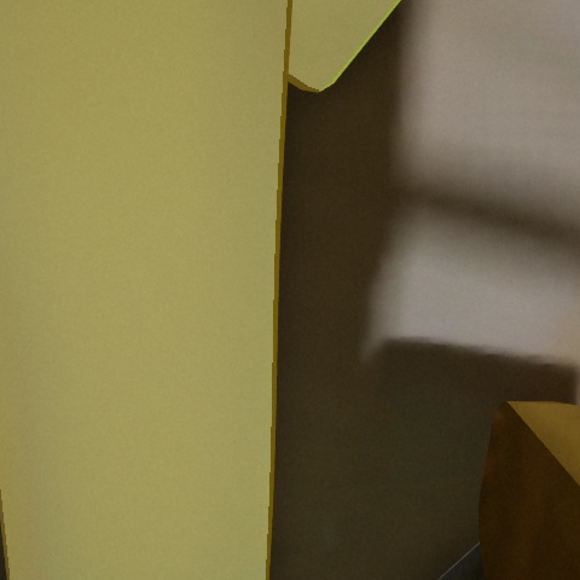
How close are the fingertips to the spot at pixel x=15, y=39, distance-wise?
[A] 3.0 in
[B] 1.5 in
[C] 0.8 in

[B] 1.5 in

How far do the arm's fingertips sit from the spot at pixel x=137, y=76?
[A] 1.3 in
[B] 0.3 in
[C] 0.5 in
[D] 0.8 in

[A] 1.3 in

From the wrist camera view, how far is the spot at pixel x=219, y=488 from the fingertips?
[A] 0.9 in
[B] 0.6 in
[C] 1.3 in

[C] 1.3 in

